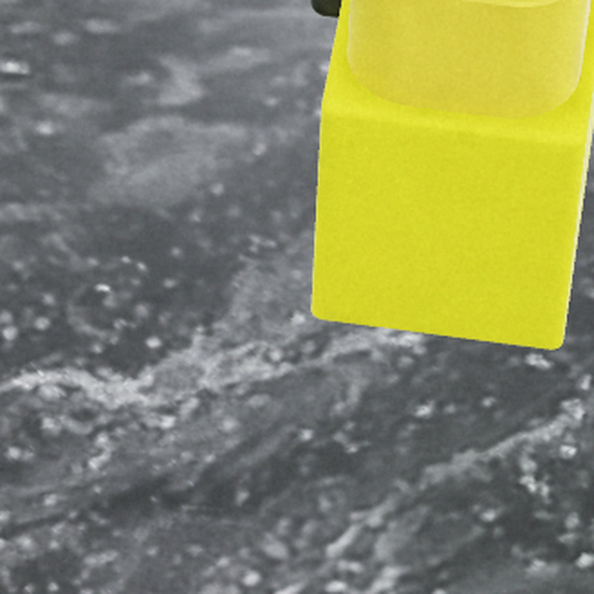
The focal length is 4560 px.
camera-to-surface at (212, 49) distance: 781 mm.
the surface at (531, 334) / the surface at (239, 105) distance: 216 mm.
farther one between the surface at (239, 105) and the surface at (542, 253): The surface at (239, 105).
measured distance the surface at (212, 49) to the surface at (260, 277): 52 mm.
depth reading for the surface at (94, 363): 732 mm.
